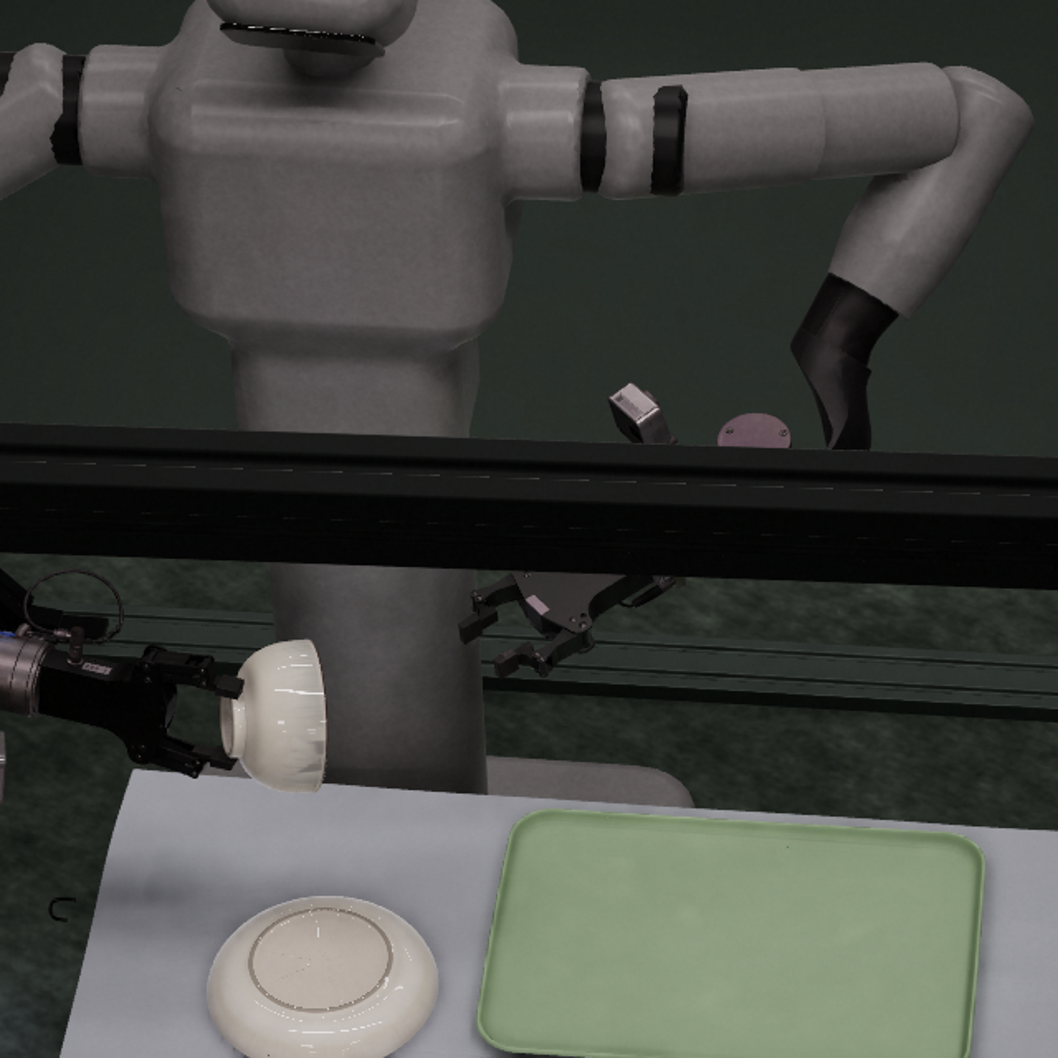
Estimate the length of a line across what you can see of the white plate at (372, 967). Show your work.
Physical size ≈ 17.6 cm
Opposite edges: (208, 976), (438, 976)
Size in the image = 438 − 208 = 230 px
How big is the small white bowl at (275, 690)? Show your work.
Physical size ≈ 10.6 cm
Opposite edges: (273, 644), (273, 789)
Size in the image = 789 − 644 = 145 px
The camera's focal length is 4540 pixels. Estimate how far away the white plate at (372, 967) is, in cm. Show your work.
Depth = focal length × physical size / size in the image = 4540 × 17.6 / 230 = 347.4 cm
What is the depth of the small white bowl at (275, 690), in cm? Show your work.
Depth = focal length × physical size / size in the image = 4540 × 10.6 / 145 = 331.9 cm
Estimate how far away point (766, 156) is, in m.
3.402
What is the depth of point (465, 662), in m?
3.740
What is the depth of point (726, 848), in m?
3.590
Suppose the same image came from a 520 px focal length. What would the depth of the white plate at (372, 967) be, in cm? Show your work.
Depth = focal length × physical size / size in the image = 520 × 17.6 / 230 = 39.8 cm
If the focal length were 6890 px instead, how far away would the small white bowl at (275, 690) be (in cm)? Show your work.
Depth = focal length × physical size / size in the image = 6890 × 10.6 / 145 = 503.7 cm
